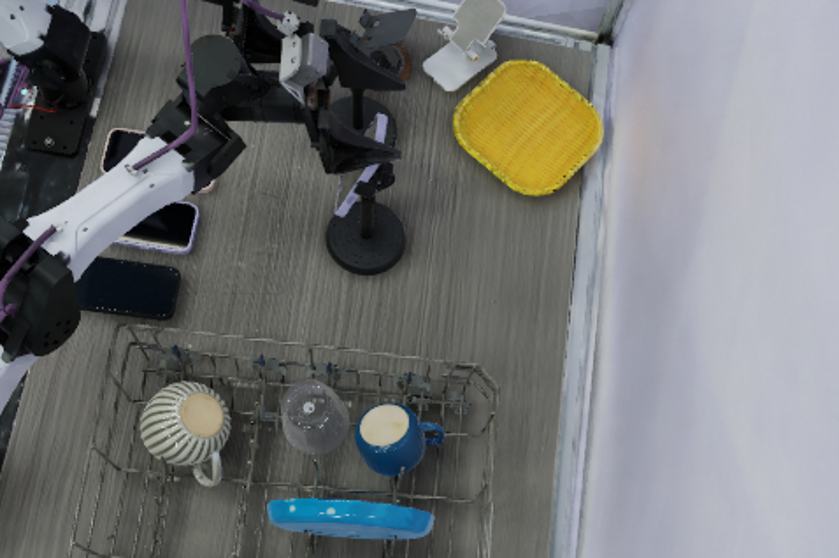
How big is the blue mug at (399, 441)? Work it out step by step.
Actual size ≈ 9.2 cm
Edges: (369, 409), (419, 462)
Size in the image = √((419 - 369)² + (462 - 409)²) = 73 px
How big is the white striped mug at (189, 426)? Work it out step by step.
Actual size ≈ 10.1 cm
Edges: (147, 402), (222, 445)
Size in the image = √((222 - 147)² + (445 - 402)²) = 86 px
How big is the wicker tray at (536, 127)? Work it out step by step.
Actual size ≈ 20.2 cm
Edges: (478, 84), (578, 170)
Size in the image = √((578 - 478)² + (170 - 84)²) = 132 px
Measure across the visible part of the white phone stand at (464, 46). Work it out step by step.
Actual size ≈ 16.0 cm
Edges: (437, 83), (501, 0)
Size in the image = √((501 - 437)² + (83 - 0)²) = 105 px
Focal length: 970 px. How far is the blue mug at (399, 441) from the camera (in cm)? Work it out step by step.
Distance = focal length × actual size / size in the image = 970 × 9.2 / 73 = 122.2 cm
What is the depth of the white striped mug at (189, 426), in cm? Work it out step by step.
Distance = focal length × actual size / size in the image = 970 × 10.1 / 86 = 113.9 cm
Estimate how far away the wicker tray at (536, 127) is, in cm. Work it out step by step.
Distance = focal length × actual size / size in the image = 970 × 20.2 / 132 = 148.4 cm
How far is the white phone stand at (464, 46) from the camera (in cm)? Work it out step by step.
Distance = focal length × actual size / size in the image = 970 × 16.0 / 105 = 147.8 cm
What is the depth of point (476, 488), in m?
1.32
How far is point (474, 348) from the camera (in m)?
1.38
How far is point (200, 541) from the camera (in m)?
1.24
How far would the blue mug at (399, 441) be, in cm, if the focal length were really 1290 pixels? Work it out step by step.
Distance = focal length × actual size / size in the image = 1290 × 9.2 / 73 = 162.6 cm
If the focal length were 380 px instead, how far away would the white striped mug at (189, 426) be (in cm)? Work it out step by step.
Distance = focal length × actual size / size in the image = 380 × 10.1 / 86 = 44.6 cm
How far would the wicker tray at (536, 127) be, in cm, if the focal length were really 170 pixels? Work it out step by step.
Distance = focal length × actual size / size in the image = 170 × 20.2 / 132 = 26.0 cm
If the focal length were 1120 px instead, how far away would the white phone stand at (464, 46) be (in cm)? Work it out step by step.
Distance = focal length × actual size / size in the image = 1120 × 16.0 / 105 = 170.7 cm
